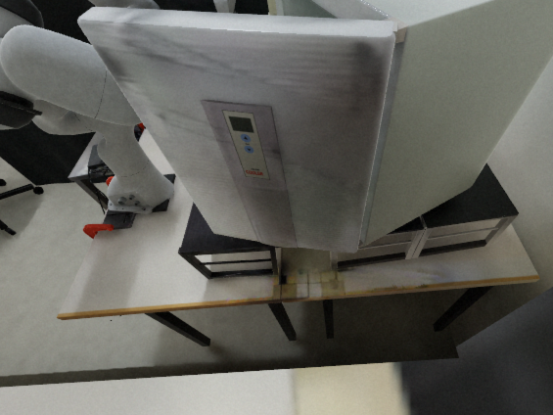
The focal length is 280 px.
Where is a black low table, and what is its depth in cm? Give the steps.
Position in the image: (202, 232)
Endpoints: (185, 232), (268, 275)
Apparent size = √((268 - 185)² + (275 - 232)²) = 93 px
Real size ≈ 24.9 cm
Depth = focal length · real size / apparent size = 280 · 24.9 / 93 = 75.0 cm
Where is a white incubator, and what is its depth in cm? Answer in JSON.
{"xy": [296, 122], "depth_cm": 35.9}
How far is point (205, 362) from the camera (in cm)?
139.6
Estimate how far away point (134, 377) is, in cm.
137.5
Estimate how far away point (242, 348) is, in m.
1.423
